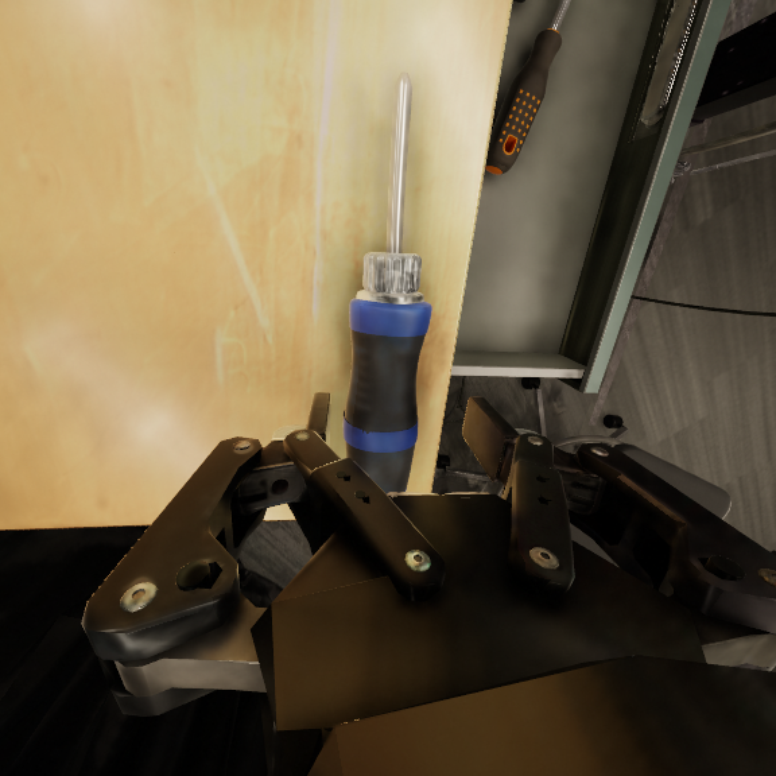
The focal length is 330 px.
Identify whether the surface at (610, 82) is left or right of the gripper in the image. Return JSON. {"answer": "right"}
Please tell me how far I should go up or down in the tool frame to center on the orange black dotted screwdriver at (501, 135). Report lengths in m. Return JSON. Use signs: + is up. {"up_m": 0.167}
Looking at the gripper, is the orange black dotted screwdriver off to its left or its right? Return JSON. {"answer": "right"}
